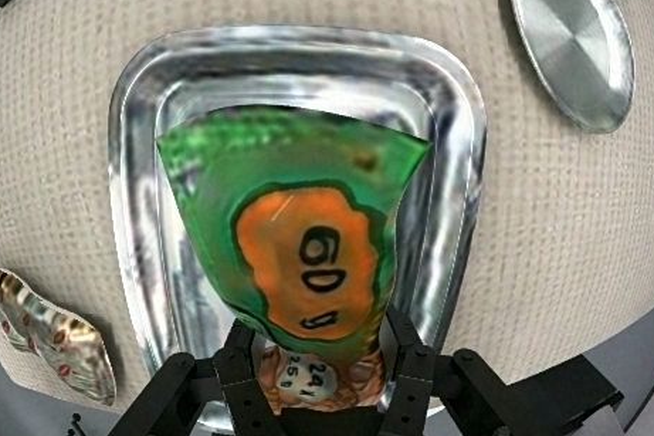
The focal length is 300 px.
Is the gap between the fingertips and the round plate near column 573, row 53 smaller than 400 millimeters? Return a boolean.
True

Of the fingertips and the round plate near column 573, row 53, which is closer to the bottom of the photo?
The fingertips

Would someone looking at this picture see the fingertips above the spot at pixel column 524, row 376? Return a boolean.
True

